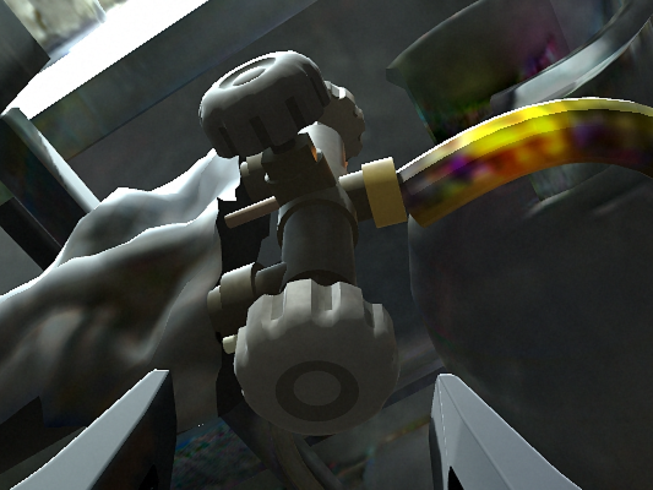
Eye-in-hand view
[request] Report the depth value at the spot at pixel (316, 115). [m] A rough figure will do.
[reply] 0.14m.
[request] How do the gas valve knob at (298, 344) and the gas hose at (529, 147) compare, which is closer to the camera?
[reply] The gas valve knob.
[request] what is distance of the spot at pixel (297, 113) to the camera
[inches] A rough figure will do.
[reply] 5in.
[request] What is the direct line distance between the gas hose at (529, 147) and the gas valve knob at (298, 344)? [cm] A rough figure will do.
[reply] 8cm.
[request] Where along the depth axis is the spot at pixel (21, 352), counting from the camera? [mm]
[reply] 152mm.
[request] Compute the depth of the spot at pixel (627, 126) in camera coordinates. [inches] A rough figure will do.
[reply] 6in.
